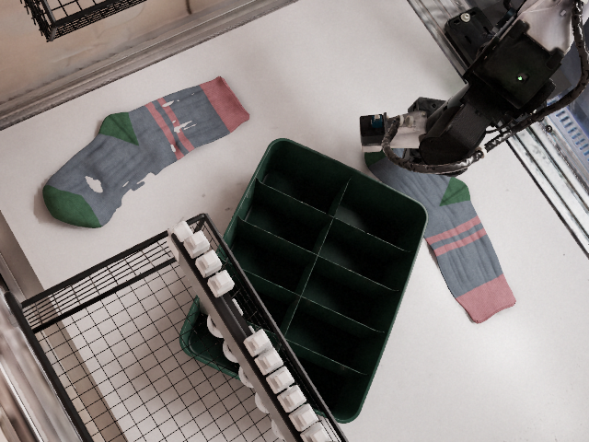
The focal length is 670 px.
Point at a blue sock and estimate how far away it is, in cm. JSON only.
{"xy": [129, 142], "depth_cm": 91.6}
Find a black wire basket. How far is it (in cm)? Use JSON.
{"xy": [16, 316], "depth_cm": 39.0}
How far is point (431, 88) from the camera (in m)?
1.047
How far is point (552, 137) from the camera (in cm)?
106.6
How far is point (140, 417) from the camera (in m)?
0.821
